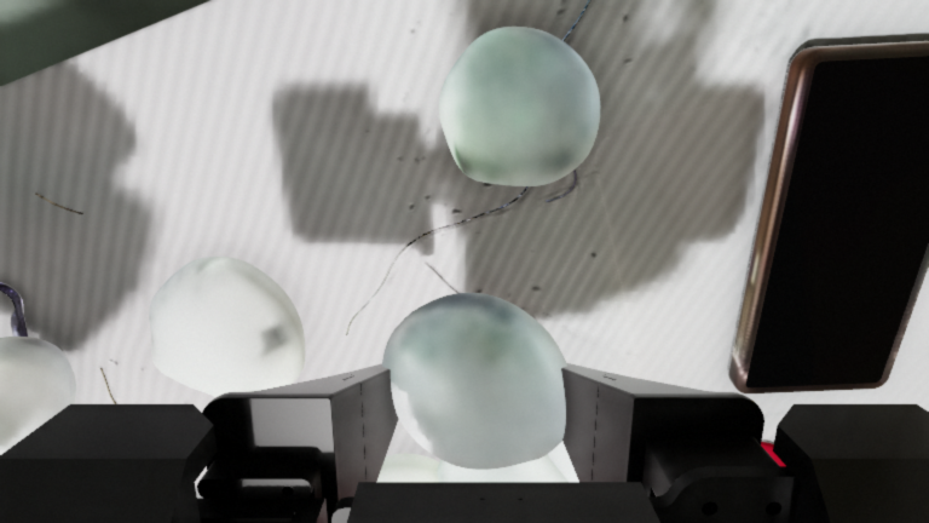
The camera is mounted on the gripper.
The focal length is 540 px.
With respect to the TCP, which is closer, the black smartphone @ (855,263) or the metal thread snips @ (17,322)?
The black smartphone.
